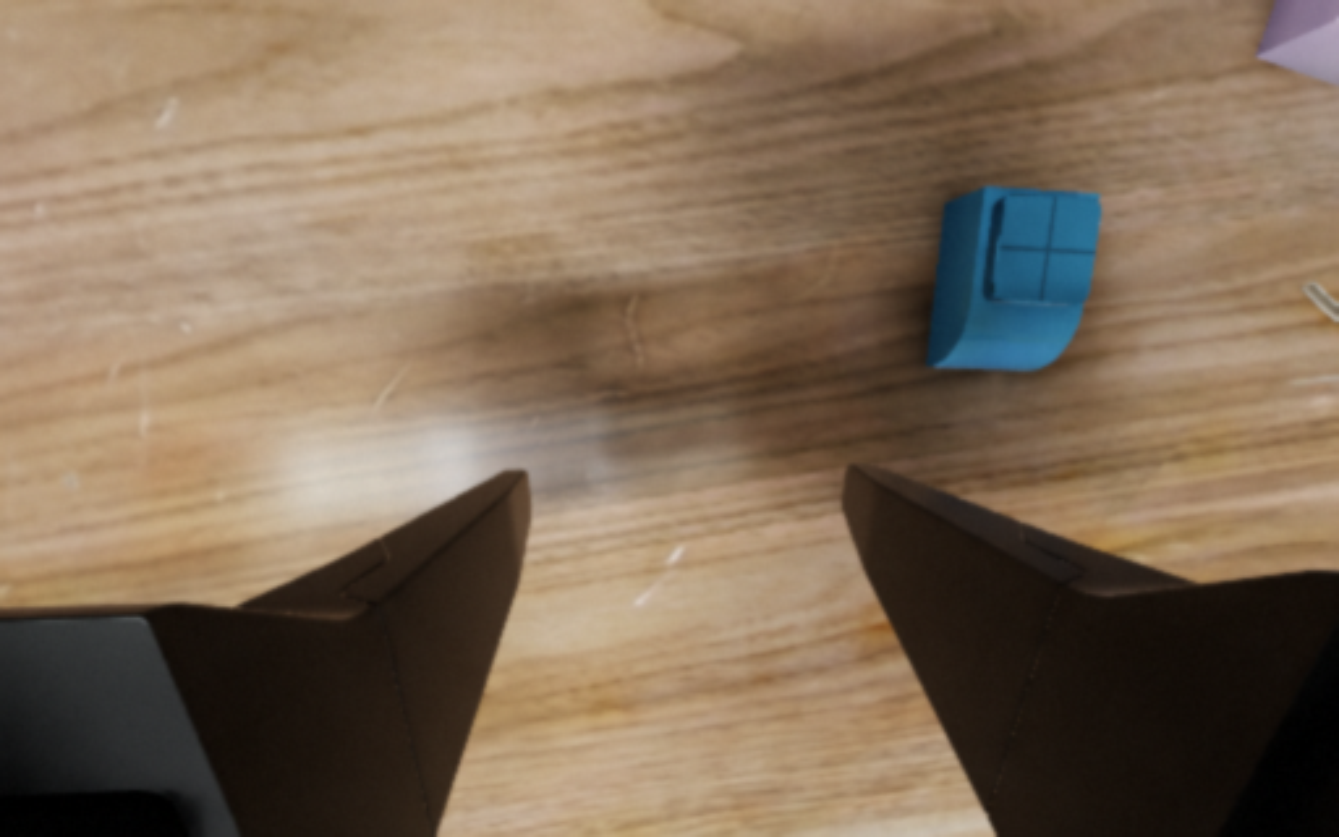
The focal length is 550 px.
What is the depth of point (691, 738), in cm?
18.2
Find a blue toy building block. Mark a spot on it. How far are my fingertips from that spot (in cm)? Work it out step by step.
Where the fingertips would meet: at (688, 492), depth ≈ 11.1 cm
Blue toy building block: at (1018, 281), depth ≈ 14.2 cm
Ahead = object depth - fingertip depth = 14.2 - 11.1 = 3.1 cm
Right of the fingertips ≈ 8.6 cm
Down from the fingertips ≈ -5.0 cm
Distance = √(ahead² + right² + down²) = √(3.1² + 8.6² + (-5.0)²) = 10.4 cm
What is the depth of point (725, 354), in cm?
16.4
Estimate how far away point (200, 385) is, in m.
0.155
